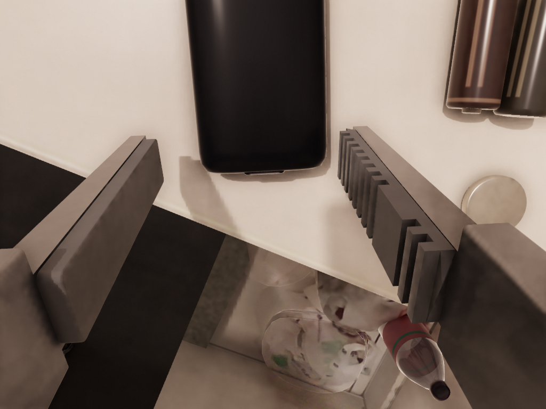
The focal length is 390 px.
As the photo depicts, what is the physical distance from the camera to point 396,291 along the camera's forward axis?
0.441 ft

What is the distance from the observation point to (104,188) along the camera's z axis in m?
0.068

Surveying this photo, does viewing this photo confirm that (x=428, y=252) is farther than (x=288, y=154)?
No

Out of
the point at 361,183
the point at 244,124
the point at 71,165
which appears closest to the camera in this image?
the point at 361,183

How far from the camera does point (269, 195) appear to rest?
0.125 m

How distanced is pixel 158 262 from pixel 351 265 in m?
0.511

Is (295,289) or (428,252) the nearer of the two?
(428,252)

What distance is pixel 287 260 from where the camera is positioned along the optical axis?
3.003 feet

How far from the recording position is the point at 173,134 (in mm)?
120

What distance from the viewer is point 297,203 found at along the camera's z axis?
126 millimetres

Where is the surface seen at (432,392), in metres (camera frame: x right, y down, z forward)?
(0.289, 0.340, 0.705)

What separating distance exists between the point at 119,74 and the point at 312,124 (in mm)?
60

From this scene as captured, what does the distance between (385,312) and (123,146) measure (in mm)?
805

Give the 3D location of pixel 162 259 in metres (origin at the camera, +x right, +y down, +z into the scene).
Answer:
(-0.169, 0.083, 0.595)

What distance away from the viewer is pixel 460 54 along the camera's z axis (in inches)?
4.24

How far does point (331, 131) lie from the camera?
121mm

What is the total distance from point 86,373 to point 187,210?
2.111ft
